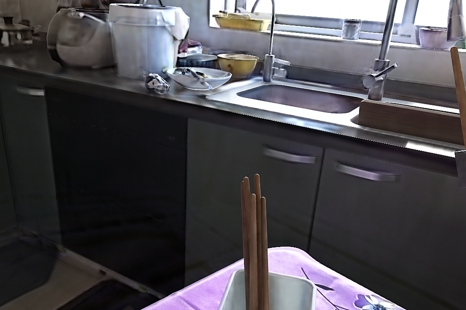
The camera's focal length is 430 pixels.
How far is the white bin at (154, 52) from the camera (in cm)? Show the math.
True size ≈ 24.8 cm
Edges: (114, 41), (187, 44)
Size in the image = √((187 − 114)² + (44 − 41)²) = 73 px
Distance = focal length × true size / size in the image = 430 × 24.8 / 73 = 146.1 cm
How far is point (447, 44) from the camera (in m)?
1.360
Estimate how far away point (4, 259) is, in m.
1.889
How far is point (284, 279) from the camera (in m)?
0.353
